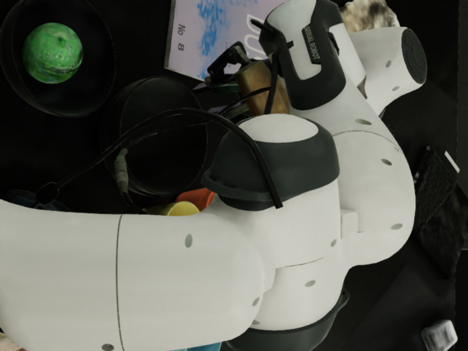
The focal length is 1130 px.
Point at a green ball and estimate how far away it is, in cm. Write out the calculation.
Location: (46, 59)
Endpoints: (30, 75), (74, 31)
Size in the image = √((74 - 30)² + (75 - 31)²) = 62 px
Physical size ≈ 8.0 cm
Depth = focal length × physical size / size in the image = 1130 × 8.0 / 62 = 145.8 cm
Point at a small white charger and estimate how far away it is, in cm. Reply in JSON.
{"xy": [440, 334], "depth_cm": 223.0}
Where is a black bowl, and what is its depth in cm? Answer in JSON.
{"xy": [103, 147], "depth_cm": 155.5}
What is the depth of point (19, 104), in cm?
149.2
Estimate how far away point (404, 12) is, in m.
2.205
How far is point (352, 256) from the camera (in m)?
1.014
